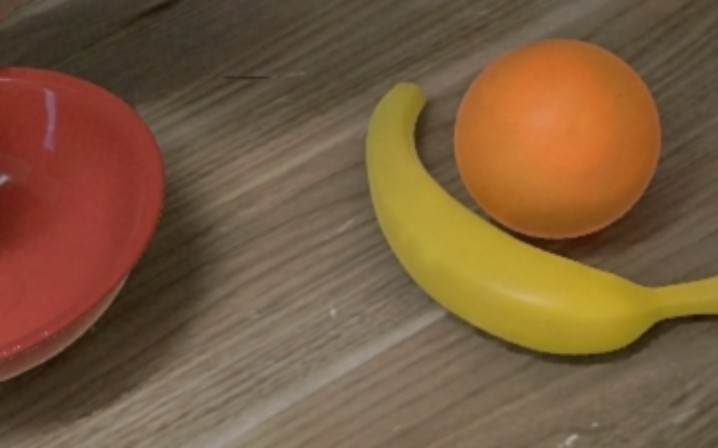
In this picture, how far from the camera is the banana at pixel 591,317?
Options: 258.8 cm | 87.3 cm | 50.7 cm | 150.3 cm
50.7 cm

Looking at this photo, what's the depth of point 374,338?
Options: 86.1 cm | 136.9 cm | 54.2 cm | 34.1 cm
54.2 cm

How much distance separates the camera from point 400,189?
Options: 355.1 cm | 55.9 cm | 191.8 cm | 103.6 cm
55.9 cm

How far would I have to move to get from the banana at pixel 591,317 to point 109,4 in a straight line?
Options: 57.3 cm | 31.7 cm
31.7 cm

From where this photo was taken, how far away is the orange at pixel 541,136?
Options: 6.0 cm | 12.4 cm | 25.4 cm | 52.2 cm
52.2 cm

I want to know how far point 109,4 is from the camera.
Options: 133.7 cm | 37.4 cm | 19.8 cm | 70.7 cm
70.7 cm

